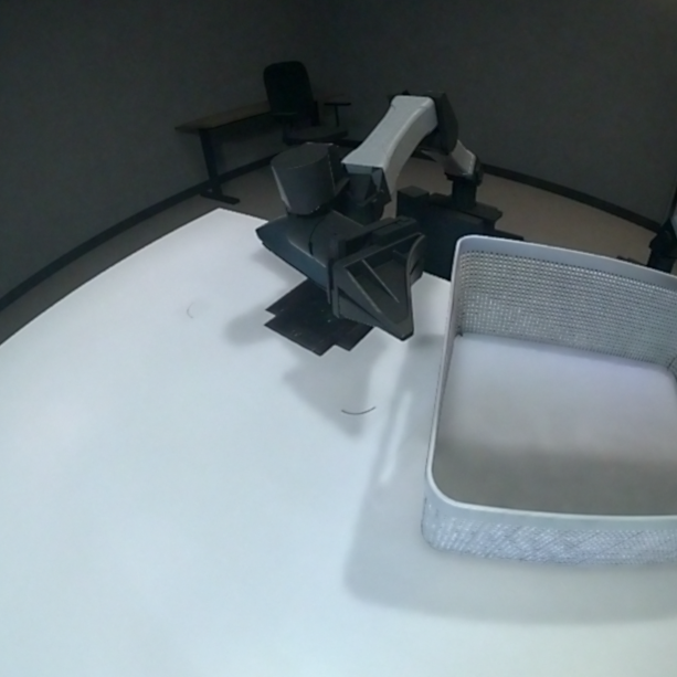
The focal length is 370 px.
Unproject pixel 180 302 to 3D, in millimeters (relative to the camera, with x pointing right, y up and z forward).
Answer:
(-242, 56, 525)

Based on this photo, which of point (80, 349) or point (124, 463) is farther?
point (80, 349)

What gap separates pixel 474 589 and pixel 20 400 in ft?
1.995

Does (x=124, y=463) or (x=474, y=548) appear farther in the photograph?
(x=124, y=463)

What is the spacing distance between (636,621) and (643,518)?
16.1 cm

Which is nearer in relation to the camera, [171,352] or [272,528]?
[272,528]

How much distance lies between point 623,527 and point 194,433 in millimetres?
368

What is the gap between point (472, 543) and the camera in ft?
0.689

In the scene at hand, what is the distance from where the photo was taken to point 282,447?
33.3 centimetres

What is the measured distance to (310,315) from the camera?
47.2 centimetres

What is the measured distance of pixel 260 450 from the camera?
332mm

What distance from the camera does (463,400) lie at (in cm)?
34.8

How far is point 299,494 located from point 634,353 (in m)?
0.422

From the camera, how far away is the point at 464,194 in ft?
2.611

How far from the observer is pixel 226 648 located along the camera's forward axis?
19.7cm

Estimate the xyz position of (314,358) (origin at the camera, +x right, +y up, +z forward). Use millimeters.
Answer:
(-28, -23, 416)

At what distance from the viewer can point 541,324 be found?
0.380 m

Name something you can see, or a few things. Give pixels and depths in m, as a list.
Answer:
- container (603, 462): 0.270 m
